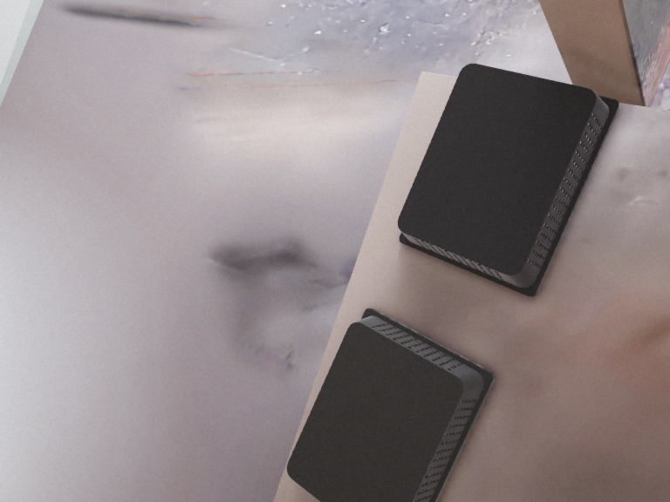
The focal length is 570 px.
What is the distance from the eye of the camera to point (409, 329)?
45.76 inches

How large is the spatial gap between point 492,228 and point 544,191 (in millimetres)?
109

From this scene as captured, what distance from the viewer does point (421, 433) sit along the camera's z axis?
1034 millimetres

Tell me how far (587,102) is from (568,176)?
0.420 ft

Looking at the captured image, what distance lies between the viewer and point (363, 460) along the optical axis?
42.58 inches

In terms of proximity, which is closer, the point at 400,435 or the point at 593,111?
the point at 593,111

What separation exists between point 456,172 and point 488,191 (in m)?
0.071

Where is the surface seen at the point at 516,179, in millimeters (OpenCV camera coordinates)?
(323, -128, 1014)

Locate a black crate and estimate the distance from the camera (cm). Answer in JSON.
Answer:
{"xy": [360, 421], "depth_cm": 109.5}

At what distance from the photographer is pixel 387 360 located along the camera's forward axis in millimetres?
1085

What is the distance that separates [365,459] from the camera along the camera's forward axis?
1080 millimetres

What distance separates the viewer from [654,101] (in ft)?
3.696

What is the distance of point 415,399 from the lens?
1.049m

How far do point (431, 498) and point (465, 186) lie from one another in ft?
1.968

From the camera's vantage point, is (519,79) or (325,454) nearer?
(519,79)

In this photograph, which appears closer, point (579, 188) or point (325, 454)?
point (579, 188)

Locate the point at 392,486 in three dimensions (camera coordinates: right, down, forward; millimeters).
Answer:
(105, 433, 1048)

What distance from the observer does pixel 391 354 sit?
3.555 feet
